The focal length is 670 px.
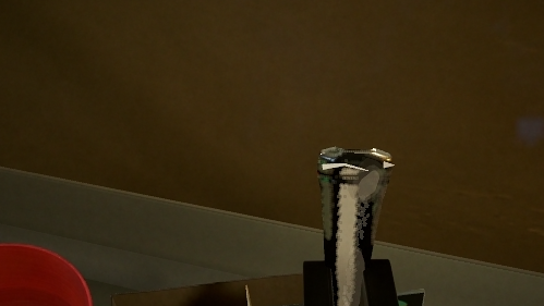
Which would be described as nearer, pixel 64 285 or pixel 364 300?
pixel 364 300

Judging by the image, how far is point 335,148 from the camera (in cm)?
14.1

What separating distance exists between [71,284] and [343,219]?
0.272 meters

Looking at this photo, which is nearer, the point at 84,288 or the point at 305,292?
the point at 305,292

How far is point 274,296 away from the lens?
11.78 inches

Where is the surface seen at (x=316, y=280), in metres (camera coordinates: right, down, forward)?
(0.010, 0.030, 0.156)

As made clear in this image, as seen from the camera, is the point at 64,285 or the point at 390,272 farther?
the point at 64,285

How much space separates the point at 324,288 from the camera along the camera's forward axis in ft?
0.499

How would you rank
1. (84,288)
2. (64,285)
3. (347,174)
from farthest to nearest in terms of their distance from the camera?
(64,285), (84,288), (347,174)

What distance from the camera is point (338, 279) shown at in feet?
0.536

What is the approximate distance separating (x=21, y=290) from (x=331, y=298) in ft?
1.015

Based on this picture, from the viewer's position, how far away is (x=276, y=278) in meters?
0.290

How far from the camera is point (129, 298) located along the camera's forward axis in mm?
289

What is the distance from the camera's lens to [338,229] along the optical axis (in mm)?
153

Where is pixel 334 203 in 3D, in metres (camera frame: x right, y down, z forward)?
(0.014, 0.011, 0.148)

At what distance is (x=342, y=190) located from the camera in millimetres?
145

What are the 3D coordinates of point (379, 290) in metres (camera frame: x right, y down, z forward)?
(0.024, 0.031, 0.150)

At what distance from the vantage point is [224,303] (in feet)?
0.979

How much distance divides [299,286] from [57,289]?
6.74 inches

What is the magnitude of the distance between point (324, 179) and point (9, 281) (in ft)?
1.032

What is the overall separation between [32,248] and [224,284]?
15.2 cm

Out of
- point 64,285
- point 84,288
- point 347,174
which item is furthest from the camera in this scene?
point 64,285
